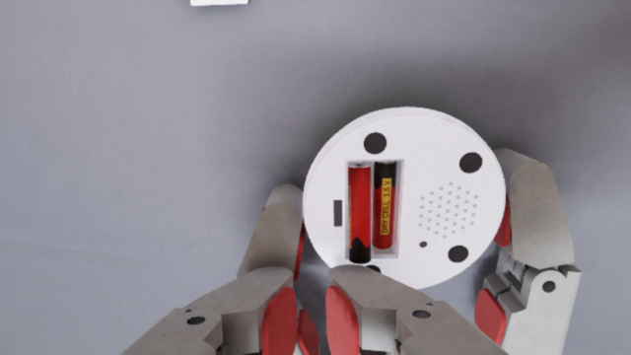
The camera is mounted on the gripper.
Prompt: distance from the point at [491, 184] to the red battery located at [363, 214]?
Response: ~55 mm

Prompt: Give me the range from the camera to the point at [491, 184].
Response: ~178 mm

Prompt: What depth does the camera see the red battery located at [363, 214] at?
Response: ~182 mm

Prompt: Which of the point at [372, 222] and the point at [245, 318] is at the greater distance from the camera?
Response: The point at [372, 222]

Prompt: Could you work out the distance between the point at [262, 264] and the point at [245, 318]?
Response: ~48 mm

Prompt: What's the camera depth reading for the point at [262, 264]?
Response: ~194 mm

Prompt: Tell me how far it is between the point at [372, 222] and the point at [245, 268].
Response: ~62 mm

